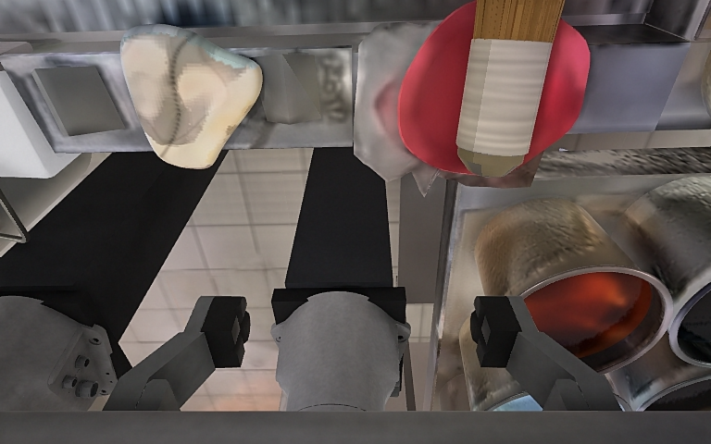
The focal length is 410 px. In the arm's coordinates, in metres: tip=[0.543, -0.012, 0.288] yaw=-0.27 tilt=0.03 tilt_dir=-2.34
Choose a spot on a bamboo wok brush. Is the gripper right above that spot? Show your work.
Bamboo wok brush: at (500, 147)
Where the gripper would land: (362, 98)
Offset right in the image ≈ 0.091 m
Offset up in the image ≈ -0.012 m
Image right, in the arm's axes = (cos(yaw), sin(yaw)) = (cos(-0.27), sin(-0.27)) = (0.964, -0.267)
Image up, in the arm's axes = (-sin(yaw), cos(yaw)) = (0.267, 0.964)
Move = offset right * image right + offset up * image up = 0.091 * (0.964, -0.267) + (-0.012) * (0.267, 0.964) = (0.085, -0.036) m
Target = tip + move = (0.543, -0.012) + (0.085, -0.036) = (0.628, -0.048) m
Length of the move = sqrt(0.085^2 + (-0.036)^2) = 0.092 m
Lined up (within 0.02 m)? 0.092 >= 0.02, so no
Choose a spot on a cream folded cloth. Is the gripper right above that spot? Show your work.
Cream folded cloth: at (183, 76)
Where the gripper would land: (362, 98)
Offset right in the image ≈ -0.121 m
Offset up in the image ≈ 0.022 m
Image right, in the arm's axes = (cos(yaw), sin(yaw)) = (cos(-0.27), sin(-0.27)) = (0.964, -0.267)
Image up, in the arm's axes = (-sin(yaw), cos(yaw)) = (0.267, 0.964)
Move = offset right * image right + offset up * image up = -0.121 * (0.964, -0.267) + 0.022 * (0.267, 0.964) = (-0.111, 0.054) m
Target = tip + move = (0.543, -0.012) + (-0.111, 0.054) = (0.432, 0.042) m
Length of the move = sqrt((-0.111)^2 + 0.054^2) = 0.123 m
Lined up (within 0.02 m)? 0.123 >= 0.02, so no
